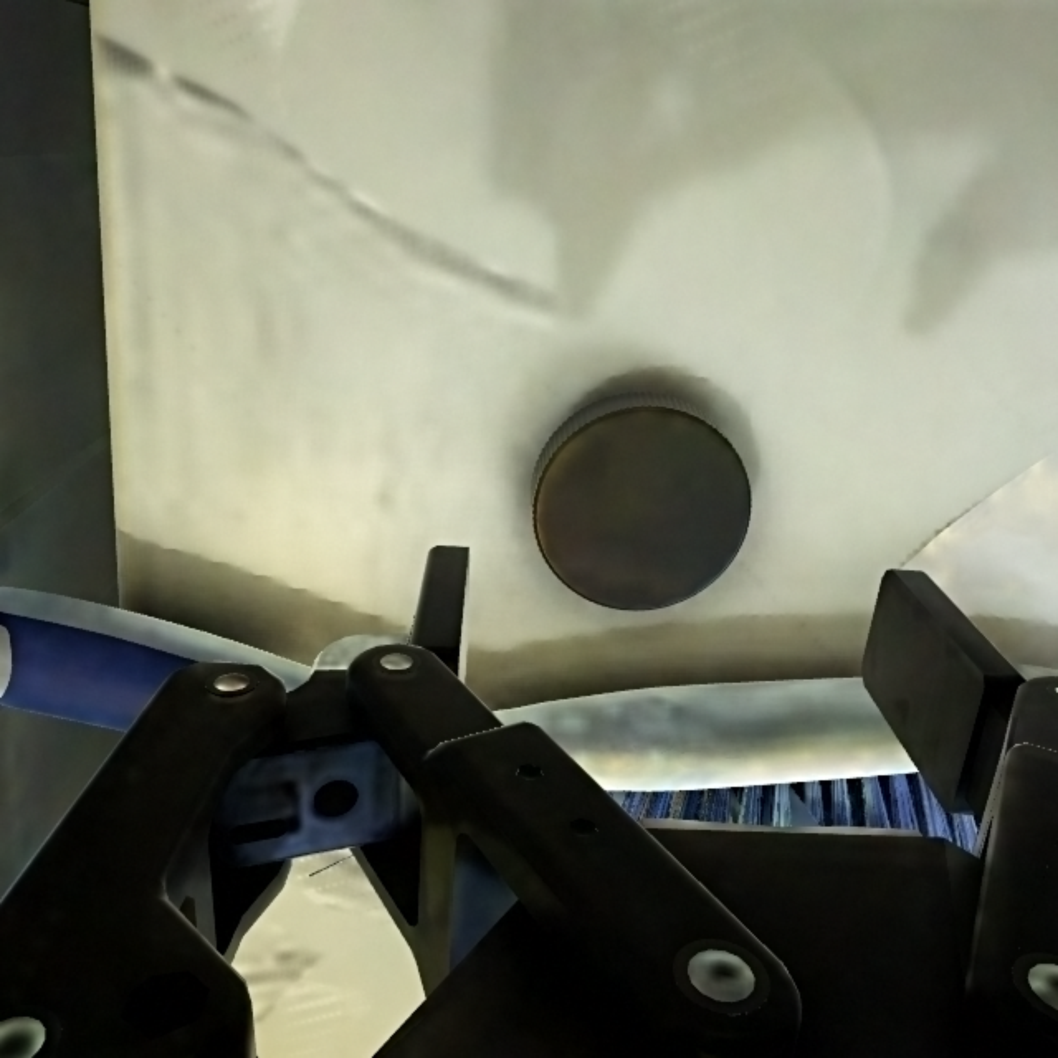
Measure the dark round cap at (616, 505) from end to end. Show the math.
True size ≈ 5.0 cm
Edge pixels: (532, 522), (748, 479)
Size in the image = √((748 - 532)² + (522 - 479)²) = 220 px
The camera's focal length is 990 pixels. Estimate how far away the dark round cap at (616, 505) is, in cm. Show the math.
Distance = focal length · true size / size in the image = 990 · 5.0 / 220 = 22.5 cm
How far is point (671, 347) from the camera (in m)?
0.226
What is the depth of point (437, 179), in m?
0.210
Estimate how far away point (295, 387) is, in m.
0.227
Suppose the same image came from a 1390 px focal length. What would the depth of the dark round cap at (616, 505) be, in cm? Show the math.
Distance = focal length · true size / size in the image = 1390 · 5.0 / 220 = 31.6 cm
